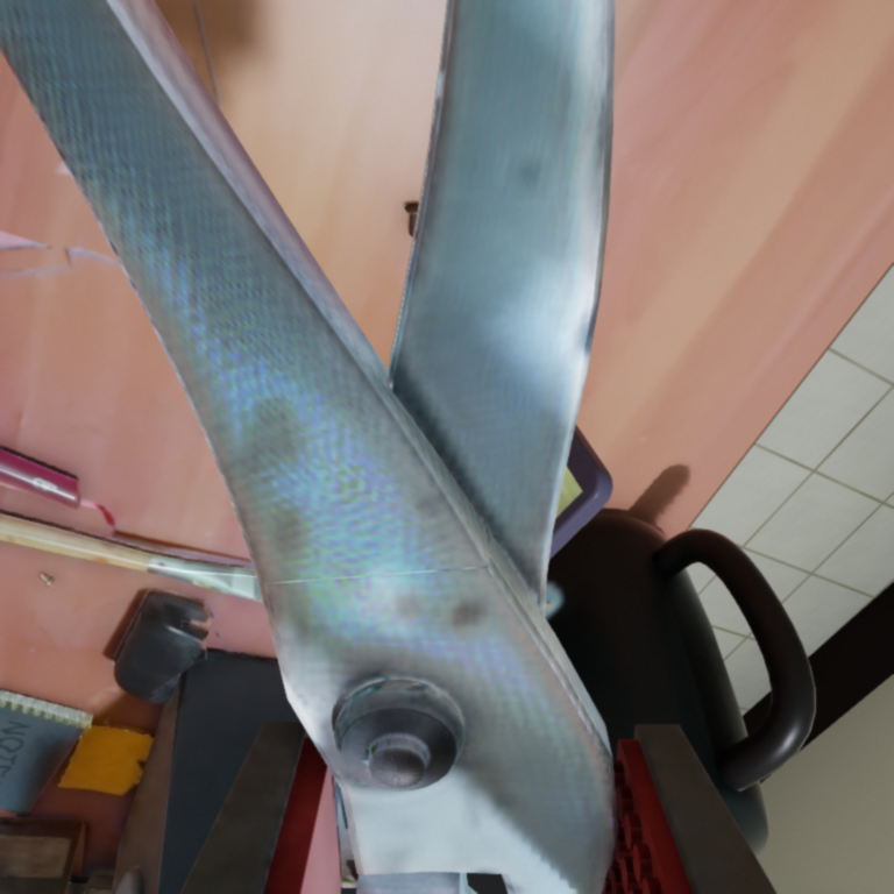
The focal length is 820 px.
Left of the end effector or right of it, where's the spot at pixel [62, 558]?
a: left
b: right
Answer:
a: left
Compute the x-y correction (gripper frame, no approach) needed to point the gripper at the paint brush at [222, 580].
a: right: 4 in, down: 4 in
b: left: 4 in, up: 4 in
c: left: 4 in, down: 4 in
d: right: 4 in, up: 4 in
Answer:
c: left: 4 in, down: 4 in
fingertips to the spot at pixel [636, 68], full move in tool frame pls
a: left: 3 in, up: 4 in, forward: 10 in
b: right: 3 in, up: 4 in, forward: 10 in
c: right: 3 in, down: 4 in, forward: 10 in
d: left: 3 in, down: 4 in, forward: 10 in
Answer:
b: right: 3 in, up: 4 in, forward: 10 in
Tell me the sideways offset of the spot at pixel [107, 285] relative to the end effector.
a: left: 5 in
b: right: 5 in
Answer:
a: left: 5 in
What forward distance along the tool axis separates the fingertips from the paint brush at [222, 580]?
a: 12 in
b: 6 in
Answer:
a: 12 in
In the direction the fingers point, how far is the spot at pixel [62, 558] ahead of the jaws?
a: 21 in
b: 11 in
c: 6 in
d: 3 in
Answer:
b: 11 in
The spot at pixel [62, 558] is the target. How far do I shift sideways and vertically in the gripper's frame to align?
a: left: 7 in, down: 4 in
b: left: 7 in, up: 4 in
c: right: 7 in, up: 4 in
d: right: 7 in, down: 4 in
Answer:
a: left: 7 in, down: 4 in
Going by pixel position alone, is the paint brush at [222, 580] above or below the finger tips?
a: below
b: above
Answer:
b: above
